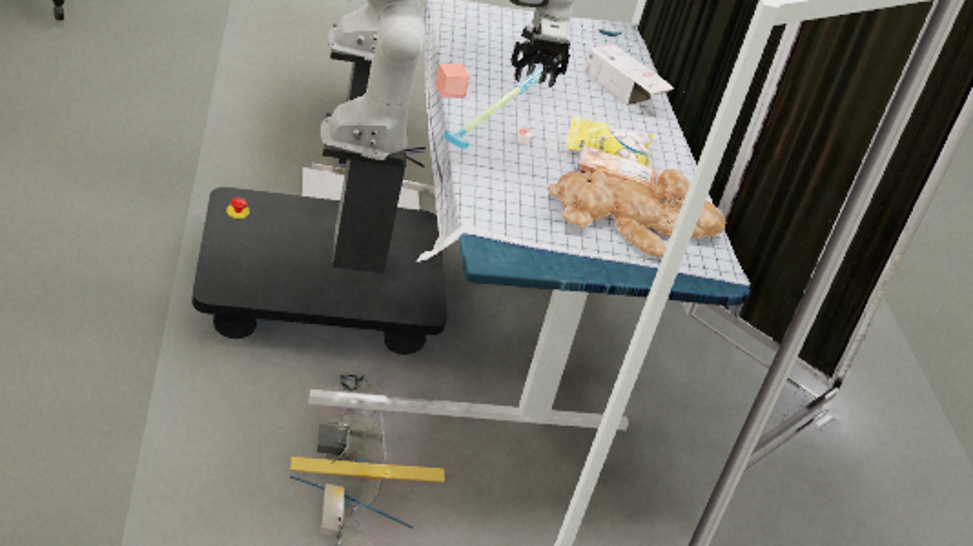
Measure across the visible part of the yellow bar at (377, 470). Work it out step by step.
True span ≈ 39.5 cm
Endpoints: (291, 463), (444, 476)
Span in the image = √((444 − 291)² + (476 − 463)²) = 154 px
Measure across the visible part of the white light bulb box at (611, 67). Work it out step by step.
True span ≈ 22.8 cm
Endpoints: (589, 51), (650, 96)
Span in the image = √((650 − 589)² + (96 − 51)²) = 76 px
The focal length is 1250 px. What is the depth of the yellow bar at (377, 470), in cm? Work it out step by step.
Depth = focal length × true span / span in the image = 1250 × 39.5 / 154 = 320.6 cm
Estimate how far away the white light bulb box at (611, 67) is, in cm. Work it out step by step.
Depth = focal length × true span / span in the image = 1250 × 22.8 / 76 = 375.0 cm
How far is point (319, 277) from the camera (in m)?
3.614
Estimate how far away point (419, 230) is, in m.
3.908
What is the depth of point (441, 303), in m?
3.639
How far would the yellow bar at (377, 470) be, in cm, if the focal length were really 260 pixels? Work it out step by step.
Depth = focal length × true span / span in the image = 260 × 39.5 / 154 = 66.7 cm
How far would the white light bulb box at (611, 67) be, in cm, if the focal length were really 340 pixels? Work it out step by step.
Depth = focal length × true span / span in the image = 340 × 22.8 / 76 = 102.0 cm
